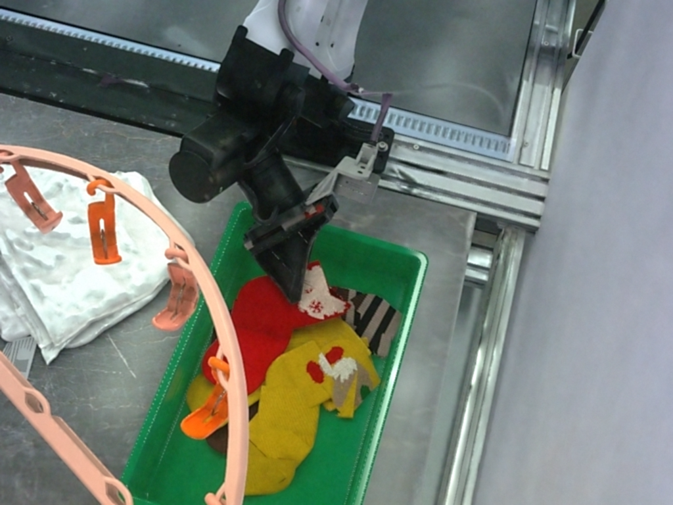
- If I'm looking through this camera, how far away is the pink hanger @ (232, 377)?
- Approx. 34.6 cm
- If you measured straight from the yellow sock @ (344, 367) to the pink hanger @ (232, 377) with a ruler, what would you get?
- Approx. 51.8 cm
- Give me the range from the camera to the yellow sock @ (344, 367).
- Approx. 85.5 cm
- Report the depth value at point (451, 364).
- Approx. 101.3 cm
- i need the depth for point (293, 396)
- Approx. 83.5 cm
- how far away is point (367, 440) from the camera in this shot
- Approx. 80.5 cm
